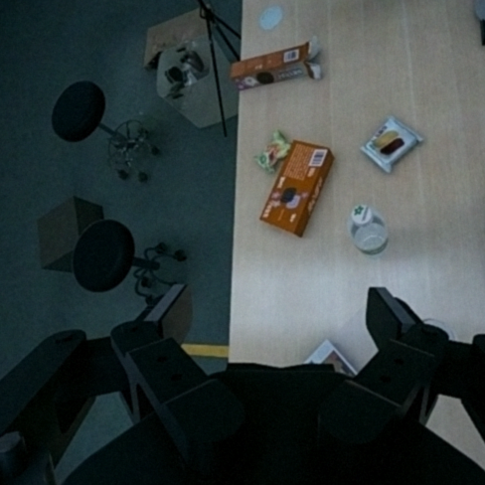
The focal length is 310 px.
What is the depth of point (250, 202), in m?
0.80
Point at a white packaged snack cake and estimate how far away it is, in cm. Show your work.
Location: (398, 143)
Edges: (376, 161), (406, 127)
Apparent size = sqrt((406 - 376)^2 + (161 - 127)^2) = 45 px
Actual size ≈ 9.4 cm
Depth = focal length * actual size / apparent size = 310 * 9.4 / 45 = 64.8 cm
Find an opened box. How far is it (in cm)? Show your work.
Location: (246, 75)
Edges: (230, 70), (312, 58)
Apparent size = sqrt((312 - 230)^2 + (70 - 58)^2) = 83 px
Actual size ≈ 22.3 cm
Depth = focal length * actual size / apparent size = 310 * 22.3 / 83 = 83.3 cm
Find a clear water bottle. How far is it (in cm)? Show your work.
Location: (372, 248)
Edges: (352, 239), (387, 228)
Apparent size = sqrt((387 - 352)^2 + (239 - 228)^2) = 37 px
Actual size ≈ 6.0 cm
Depth = focal length * actual size / apparent size = 310 * 6.0 / 37 = 50.3 cm
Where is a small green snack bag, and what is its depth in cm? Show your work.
Location: (269, 158)
Edges: (262, 166), (285, 138)
Apparent size = sqrt((285 - 262)^2 + (166 - 138)^2) = 36 px
Actual size ≈ 9.2 cm
Depth = focal length * actual size / apparent size = 310 * 9.2 / 36 = 79.2 cm
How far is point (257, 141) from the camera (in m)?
0.83
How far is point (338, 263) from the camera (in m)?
0.68
